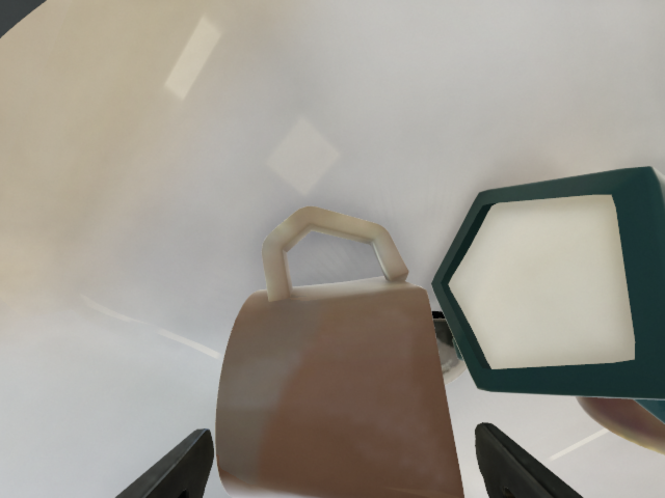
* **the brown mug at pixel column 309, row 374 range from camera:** 7.2 centimeters.
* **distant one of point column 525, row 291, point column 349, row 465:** Point column 525, row 291.
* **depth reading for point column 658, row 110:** 10.5 centimeters.
